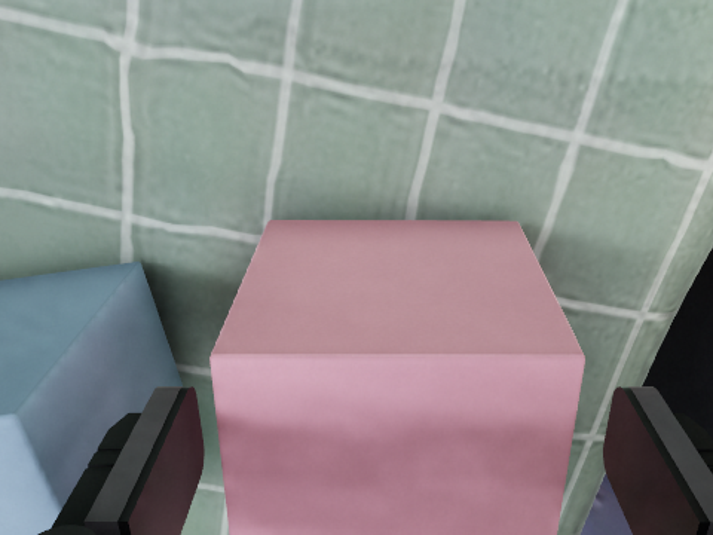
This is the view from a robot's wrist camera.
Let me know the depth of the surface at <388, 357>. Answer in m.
0.117
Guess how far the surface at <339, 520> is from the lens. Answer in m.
0.133
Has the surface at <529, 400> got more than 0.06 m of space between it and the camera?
yes
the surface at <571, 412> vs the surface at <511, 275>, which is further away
surface at <511, 275>
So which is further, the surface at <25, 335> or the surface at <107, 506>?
surface at <25, 335>
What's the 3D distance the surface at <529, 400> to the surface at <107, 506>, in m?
0.074
